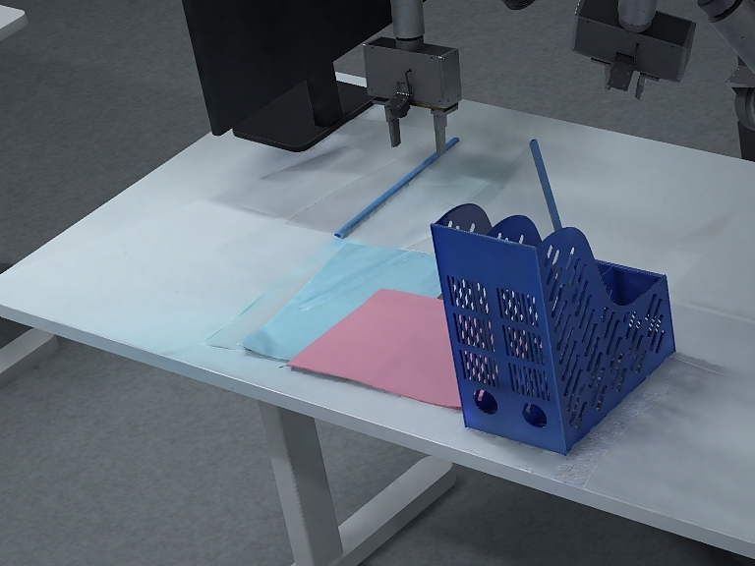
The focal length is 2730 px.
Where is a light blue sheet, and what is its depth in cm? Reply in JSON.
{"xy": [358, 283], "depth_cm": 396.6}
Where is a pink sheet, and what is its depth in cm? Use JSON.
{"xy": [392, 331], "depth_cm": 382.7}
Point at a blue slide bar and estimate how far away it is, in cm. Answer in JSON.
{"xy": [380, 201], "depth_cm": 416.0}
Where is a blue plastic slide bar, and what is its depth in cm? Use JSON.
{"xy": [557, 226], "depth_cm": 363.9}
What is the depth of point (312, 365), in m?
3.78
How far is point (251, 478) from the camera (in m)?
4.95
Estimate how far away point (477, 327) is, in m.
3.48
